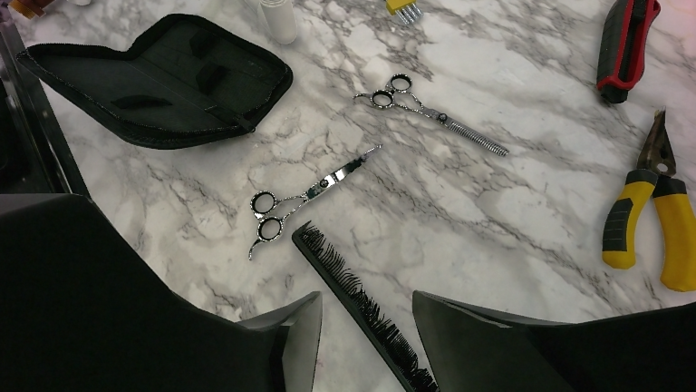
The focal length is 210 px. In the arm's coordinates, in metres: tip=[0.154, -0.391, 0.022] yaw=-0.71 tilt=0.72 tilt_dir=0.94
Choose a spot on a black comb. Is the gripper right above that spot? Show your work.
Black comb: pixel (398, 362)
Where the gripper would land: (366, 274)
Error right in the image ~ 0.023 m
Error up in the image ~ -0.066 m
Image right, in the arm's axes = (cos(yaw), sin(yaw)) = (cos(-0.71), sin(-0.71)) = (0.758, -0.652)
Image up, in the arm's axes = (-sin(yaw), cos(yaw)) = (0.652, 0.758)
Move = error right * image right + error up * image up = 0.023 * (0.758, -0.652) + (-0.066) * (0.652, 0.758) = (-0.026, -0.065) m
Goal = tip + move = (0.154, -0.391) + (-0.026, -0.065) = (0.128, -0.456) m
Distance to move = sqrt((-0.026)**2 + (-0.065)**2) = 0.070 m
Lined up (within 0.02 m)? 0.070 >= 0.02, so no
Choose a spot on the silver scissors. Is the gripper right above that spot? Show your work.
Silver scissors: pixel (491, 148)
Where the gripper would land: (366, 274)
Error right in the image ~ 0.127 m
Error up in the image ~ 0.119 m
Image right, in the arm's axes = (cos(yaw), sin(yaw)) = (cos(-0.71), sin(-0.71)) = (0.758, -0.652)
Image up, in the arm's axes = (-sin(yaw), cos(yaw)) = (0.652, 0.758)
Move = error right * image right + error up * image up = 0.127 * (0.758, -0.652) + 0.119 * (0.652, 0.758) = (0.174, 0.007) m
Goal = tip + move = (0.154, -0.391) + (0.174, 0.007) = (0.328, -0.384) m
Distance to move = sqrt(0.174**2 + 0.007**2) = 0.174 m
Lined up (within 0.02 m)? 0.174 >= 0.02, so no
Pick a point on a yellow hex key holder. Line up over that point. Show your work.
Yellow hex key holder: pixel (394, 9)
Where the gripper would land: (366, 274)
Error right in the image ~ 0.042 m
Error up in the image ~ 0.315 m
Image right, in the arm's axes = (cos(yaw), sin(yaw)) = (cos(-0.71), sin(-0.71)) = (0.758, -0.652)
Image up, in the arm's axes = (-sin(yaw), cos(yaw)) = (0.652, 0.758)
Move = error right * image right + error up * image up = 0.042 * (0.758, -0.652) + 0.315 * (0.652, 0.758) = (0.237, 0.211) m
Goal = tip + move = (0.154, -0.391) + (0.237, 0.211) = (0.391, -0.180) m
Distance to move = sqrt(0.237**2 + 0.211**2) = 0.317 m
Lined up to begin with (within 0.02 m)? 0.317 >= 0.02, so no
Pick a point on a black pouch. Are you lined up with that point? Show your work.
Black pouch: pixel (210, 99)
Where the gripper would land: (366, 274)
Error right in the image ~ -0.182 m
Error up in the image ~ 0.195 m
Image right, in the arm's axes = (cos(yaw), sin(yaw)) = (cos(-0.71), sin(-0.71)) = (0.758, -0.652)
Image up, in the arm's axes = (-sin(yaw), cos(yaw)) = (0.652, 0.758)
Move = error right * image right + error up * image up = -0.182 * (0.758, -0.652) + 0.195 * (0.652, 0.758) = (-0.011, 0.266) m
Goal = tip + move = (0.154, -0.391) + (-0.011, 0.266) = (0.143, -0.125) m
Distance to move = sqrt((-0.011)**2 + 0.266**2) = 0.266 m
Lined up (within 0.02 m)? 0.266 >= 0.02, so no
